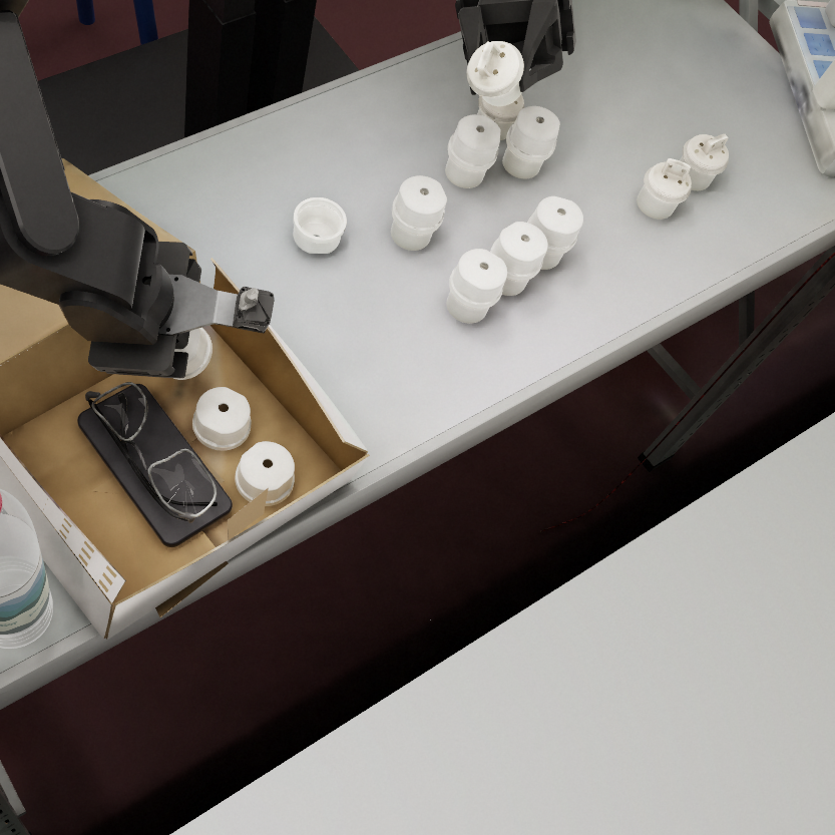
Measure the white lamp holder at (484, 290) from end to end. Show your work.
True span: about 5.3 cm
Endpoints: (464, 304), (494, 254)
Apparent span = sqrt((494 - 464)^2 + (304 - 254)^2) = 58 px
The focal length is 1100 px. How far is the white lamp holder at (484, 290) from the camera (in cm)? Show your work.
Distance = focal length * true span / apparent span = 1100 * 5.3 / 58 = 100.5 cm
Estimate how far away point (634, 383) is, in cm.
194.9
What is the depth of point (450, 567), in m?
1.741
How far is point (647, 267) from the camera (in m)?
1.108
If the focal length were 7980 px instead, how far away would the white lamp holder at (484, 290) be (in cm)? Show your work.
Distance = focal length * true span / apparent span = 7980 * 5.3 / 58 = 729.2 cm
